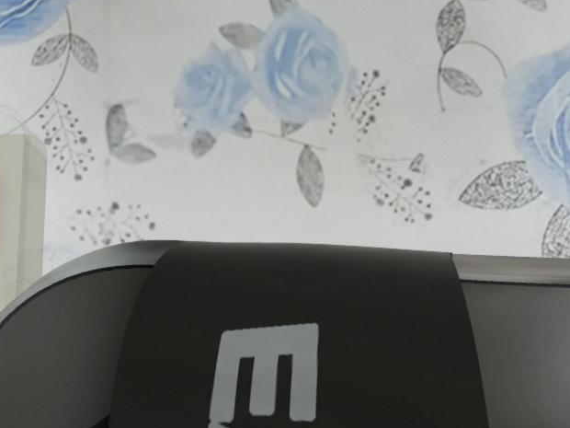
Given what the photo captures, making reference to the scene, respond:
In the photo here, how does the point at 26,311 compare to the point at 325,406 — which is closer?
the point at 325,406

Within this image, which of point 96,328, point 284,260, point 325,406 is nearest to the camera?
point 325,406

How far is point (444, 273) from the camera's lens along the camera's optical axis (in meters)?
0.104

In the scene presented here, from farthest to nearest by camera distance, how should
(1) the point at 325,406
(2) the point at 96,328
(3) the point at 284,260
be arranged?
(2) the point at 96,328
(3) the point at 284,260
(1) the point at 325,406

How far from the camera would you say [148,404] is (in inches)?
3.60

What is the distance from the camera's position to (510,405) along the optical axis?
136mm

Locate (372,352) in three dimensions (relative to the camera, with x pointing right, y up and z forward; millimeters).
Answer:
(18, -28, 84)

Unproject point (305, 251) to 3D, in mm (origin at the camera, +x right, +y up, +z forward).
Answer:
(6, -11, 120)

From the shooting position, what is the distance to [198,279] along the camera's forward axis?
0.356 ft

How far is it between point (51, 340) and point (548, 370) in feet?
0.521

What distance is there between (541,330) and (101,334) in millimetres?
142

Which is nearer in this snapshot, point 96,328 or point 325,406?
point 325,406

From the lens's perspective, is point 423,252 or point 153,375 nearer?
point 153,375

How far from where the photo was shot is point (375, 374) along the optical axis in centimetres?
8.1

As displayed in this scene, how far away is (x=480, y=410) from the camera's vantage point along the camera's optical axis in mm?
73

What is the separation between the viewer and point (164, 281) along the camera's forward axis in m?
0.110

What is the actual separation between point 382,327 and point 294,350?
1.9 cm

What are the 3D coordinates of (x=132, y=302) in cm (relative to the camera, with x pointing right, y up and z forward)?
(-4.9, -2.9, 13.6)

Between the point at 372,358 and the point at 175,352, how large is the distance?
44 millimetres

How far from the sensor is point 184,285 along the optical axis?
107 millimetres

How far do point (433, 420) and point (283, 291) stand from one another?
0.041 meters

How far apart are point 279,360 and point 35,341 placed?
0.286ft

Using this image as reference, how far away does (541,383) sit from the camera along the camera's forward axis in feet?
0.447
